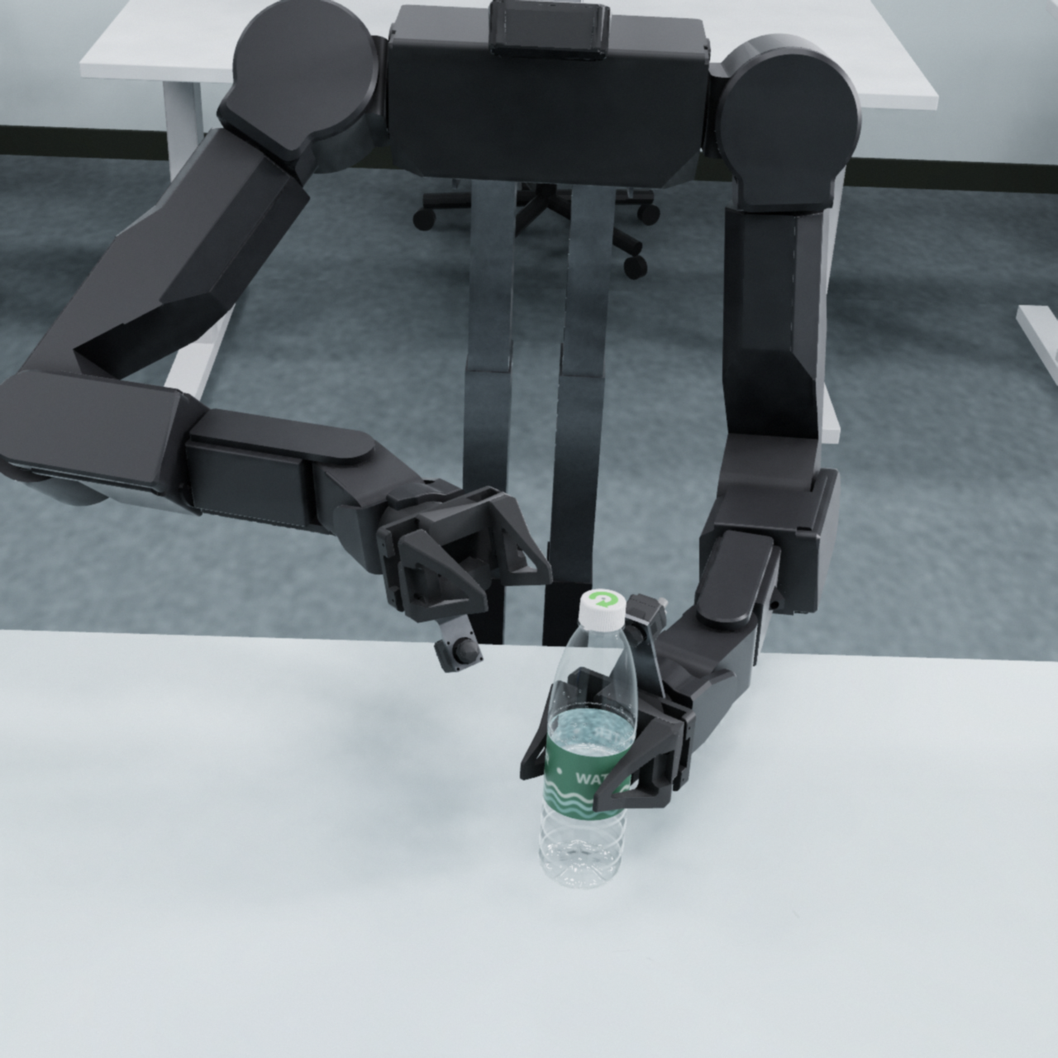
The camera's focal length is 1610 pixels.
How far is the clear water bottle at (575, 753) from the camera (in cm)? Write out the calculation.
Actual size: about 5.6 cm
Endpoints: (545, 751), (621, 758)
Size in pixels = sqrt((621 - 545)^2 + (758 - 751)^2) = 76 px
Distance from the camera = focal length * actual size / size in pixels = 1610 * 5.6 / 76 = 118.6 cm
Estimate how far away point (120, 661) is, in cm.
138.2
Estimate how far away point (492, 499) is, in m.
1.167
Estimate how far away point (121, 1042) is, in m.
1.041
